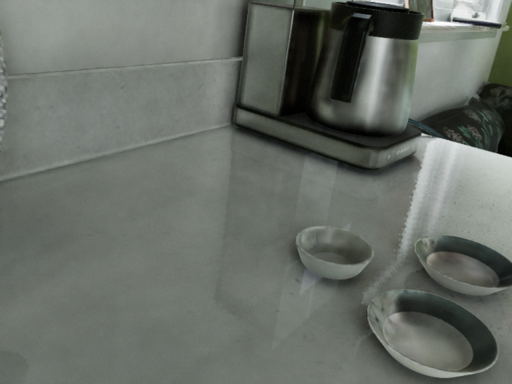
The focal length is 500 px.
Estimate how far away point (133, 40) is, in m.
0.630
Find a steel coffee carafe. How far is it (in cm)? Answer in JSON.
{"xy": [351, 91], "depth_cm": 65.3}
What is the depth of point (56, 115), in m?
0.551
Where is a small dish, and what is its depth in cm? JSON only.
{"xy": [490, 275], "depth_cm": 45.5}
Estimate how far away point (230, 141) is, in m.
0.746
